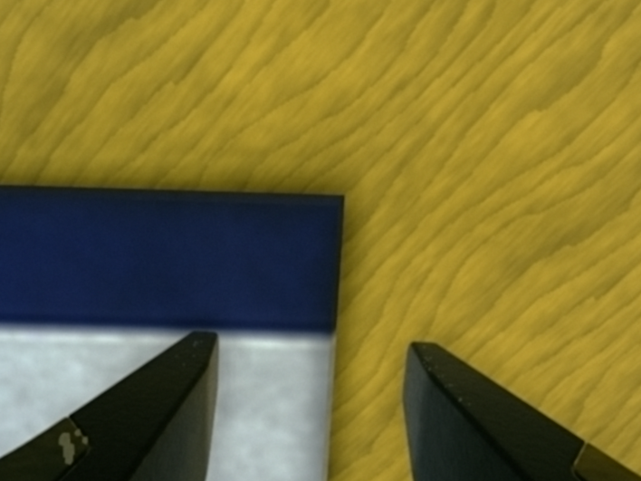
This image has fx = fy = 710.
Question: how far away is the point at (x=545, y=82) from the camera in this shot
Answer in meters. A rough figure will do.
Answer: Approx. 0.11 meters.

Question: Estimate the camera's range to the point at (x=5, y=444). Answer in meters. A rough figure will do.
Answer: Approx. 0.12 meters.

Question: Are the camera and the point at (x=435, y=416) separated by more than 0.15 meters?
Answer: No.

